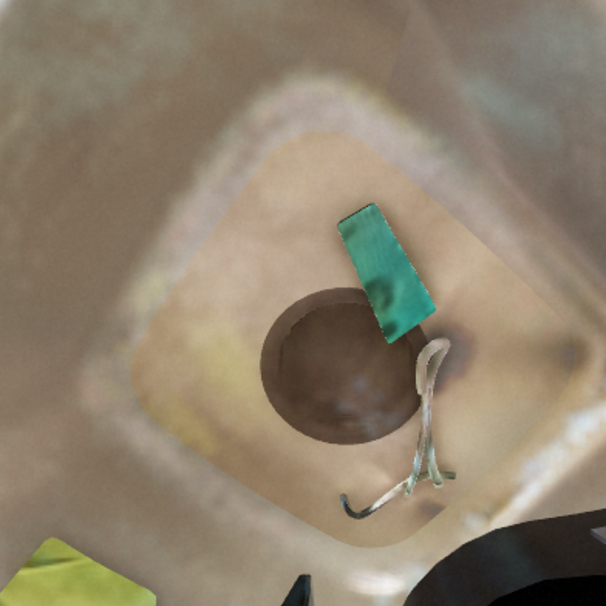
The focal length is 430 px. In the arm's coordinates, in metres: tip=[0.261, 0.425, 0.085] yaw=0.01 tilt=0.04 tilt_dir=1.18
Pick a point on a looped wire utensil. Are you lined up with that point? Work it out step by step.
Looped wire utensil: at (428, 376)
Where the gripper would land: (372, 365)
Gap right in the image: about 0.030 m
Gap up in the image: about 0.004 m
Image right, in the arm's axes = (cos(yaw), sin(yaw)) = (cos(0.01), sin(0.01)) = (1.000, 0.010)
Image up, in the arm's axes = (-sin(yaw), cos(yaw)) = (-0.010, 1.000)
Move = gap right * image right + gap up * image up = 0.030 * (1.000, 0.010) + 0.004 * (-0.010, 1.000) = (0.030, 0.004) m
Goal = tip + move = (0.261, 0.425) + (0.030, 0.004) = (0.291, 0.429) m
Distance to move = sqrt(0.030^2 + 0.004^2) = 0.030 m
Lined up (within 0.02 m)? 0.030 >= 0.02, so no
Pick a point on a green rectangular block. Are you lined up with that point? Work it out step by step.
Green rectangular block: at (390, 291)
Where the gripper would land: (372, 365)
Gap right in the image: about 0.007 m
Gap up in the image: about 0.054 m
Image right, in the arm's axes = (cos(yaw), sin(yaw)) = (cos(0.01), sin(0.01)) = (1.000, 0.010)
Image up, in the arm's axes = (-sin(yaw), cos(yaw)) = (-0.010, 1.000)
Move = gap right * image right + gap up * image up = 0.007 * (1.000, 0.010) + 0.054 * (-0.010, 1.000) = (0.006, 0.054) m
Goal = tip + move = (0.261, 0.425) + (0.006, 0.054) = (0.267, 0.479) m
Distance to move = sqrt(0.006^2 + 0.054^2) = 0.054 m
Lined up (within 0.02 m)? 0.054 >= 0.02, so no
